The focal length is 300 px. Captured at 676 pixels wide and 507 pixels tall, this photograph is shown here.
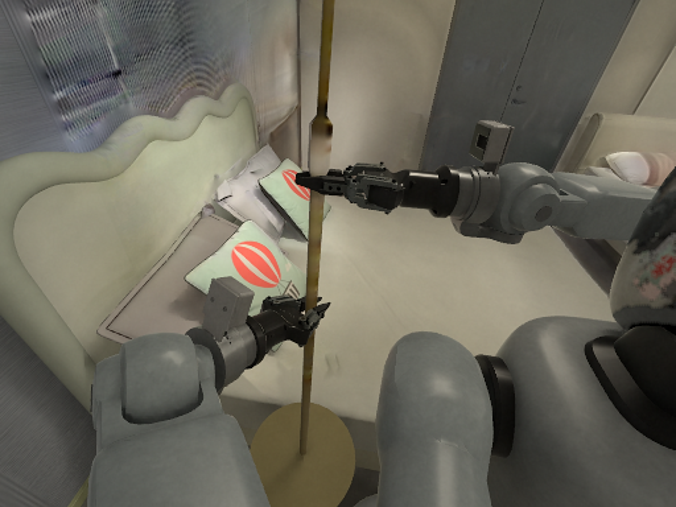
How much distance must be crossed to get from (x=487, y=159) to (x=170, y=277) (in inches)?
42.67

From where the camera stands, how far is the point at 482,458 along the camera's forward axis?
0.826ft

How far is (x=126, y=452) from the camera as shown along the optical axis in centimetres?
20.0

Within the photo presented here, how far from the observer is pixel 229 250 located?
1117 mm

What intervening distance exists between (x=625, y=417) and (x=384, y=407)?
19.8cm

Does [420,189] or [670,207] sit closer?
[670,207]

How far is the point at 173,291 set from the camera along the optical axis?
3.467 ft

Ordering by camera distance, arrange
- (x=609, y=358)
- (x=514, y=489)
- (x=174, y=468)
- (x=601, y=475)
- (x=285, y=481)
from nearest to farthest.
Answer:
(x=174, y=468)
(x=601, y=475)
(x=609, y=358)
(x=514, y=489)
(x=285, y=481)

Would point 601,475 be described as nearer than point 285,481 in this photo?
Yes

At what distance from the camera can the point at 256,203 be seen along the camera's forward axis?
1582mm

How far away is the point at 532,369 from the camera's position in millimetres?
302

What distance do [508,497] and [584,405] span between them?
5.77 inches

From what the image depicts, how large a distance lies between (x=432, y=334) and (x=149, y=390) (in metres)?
0.284

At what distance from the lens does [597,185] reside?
1.324ft

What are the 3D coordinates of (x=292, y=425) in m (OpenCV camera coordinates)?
(-0.128, 0.483, 0.849)

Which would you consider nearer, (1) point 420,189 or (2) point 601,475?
(2) point 601,475

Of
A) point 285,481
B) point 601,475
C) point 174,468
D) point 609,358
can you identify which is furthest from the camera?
point 285,481

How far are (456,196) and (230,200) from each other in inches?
52.27

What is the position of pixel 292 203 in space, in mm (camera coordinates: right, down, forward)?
(-242, -263, 1611)

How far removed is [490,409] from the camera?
10.98 inches

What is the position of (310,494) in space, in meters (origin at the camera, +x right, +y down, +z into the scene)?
(-0.065, 0.579, 0.728)

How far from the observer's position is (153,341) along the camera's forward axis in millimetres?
278
